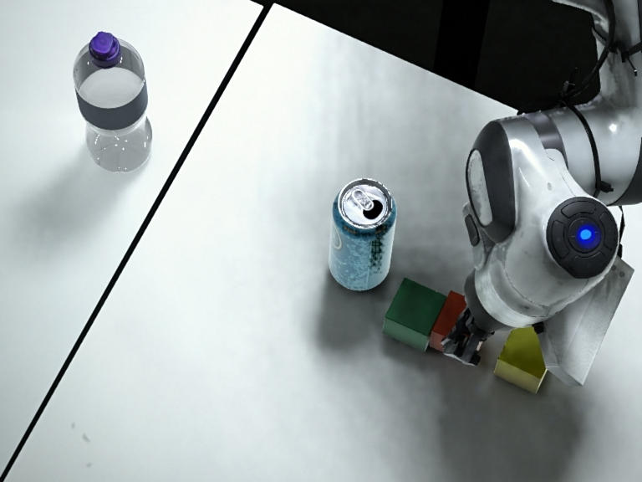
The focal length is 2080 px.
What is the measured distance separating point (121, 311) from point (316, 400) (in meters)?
0.227

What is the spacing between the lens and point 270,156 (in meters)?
2.258

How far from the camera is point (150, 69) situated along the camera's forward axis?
2296 mm

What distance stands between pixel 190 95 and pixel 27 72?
0.598 ft

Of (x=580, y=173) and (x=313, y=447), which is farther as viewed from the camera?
(x=313, y=447)

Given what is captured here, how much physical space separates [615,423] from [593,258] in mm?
379

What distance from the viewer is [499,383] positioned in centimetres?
216.5

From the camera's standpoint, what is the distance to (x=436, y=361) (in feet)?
7.128

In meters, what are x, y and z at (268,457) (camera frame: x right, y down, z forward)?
(-0.054, 0.222, 2.130)

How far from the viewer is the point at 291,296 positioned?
219.7cm

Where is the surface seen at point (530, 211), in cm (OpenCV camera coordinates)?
(18.6, -2.6, 184.1)

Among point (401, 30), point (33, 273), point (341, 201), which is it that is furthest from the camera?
point (401, 30)

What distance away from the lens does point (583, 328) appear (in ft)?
6.517

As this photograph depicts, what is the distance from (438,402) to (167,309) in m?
0.301

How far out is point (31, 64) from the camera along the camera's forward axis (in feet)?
7.528

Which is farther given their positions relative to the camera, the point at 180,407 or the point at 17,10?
the point at 17,10

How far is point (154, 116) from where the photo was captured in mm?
2274

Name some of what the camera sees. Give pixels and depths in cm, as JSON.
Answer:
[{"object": "green block", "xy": [402, 321], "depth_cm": 213.6}, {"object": "clear bottle", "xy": [118, 138], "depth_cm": 216.5}, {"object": "blue can", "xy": [360, 212], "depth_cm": 205.8}]
